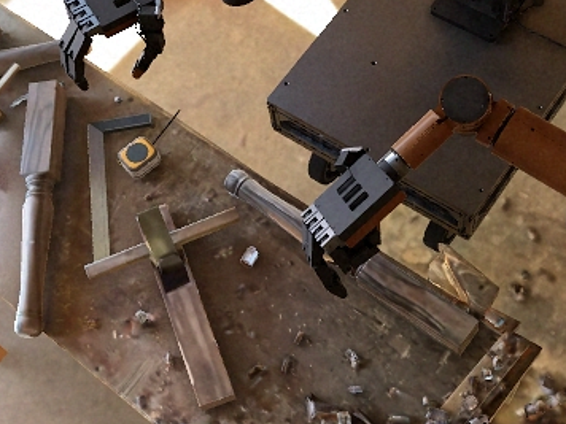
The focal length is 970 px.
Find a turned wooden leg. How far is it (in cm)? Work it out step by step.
Location: (395, 281)
Endpoints: (403, 317), (424, 285)
Size in the image = √((424 - 403)² + (317 - 285)²) = 38 px
Physical size ≈ 6.5 cm
Distance from the camera = focal length × physical size / size in the image = 970 × 6.5 / 38 = 165.9 cm
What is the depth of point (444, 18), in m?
2.23
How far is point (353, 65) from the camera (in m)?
2.22
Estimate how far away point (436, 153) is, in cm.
208.9
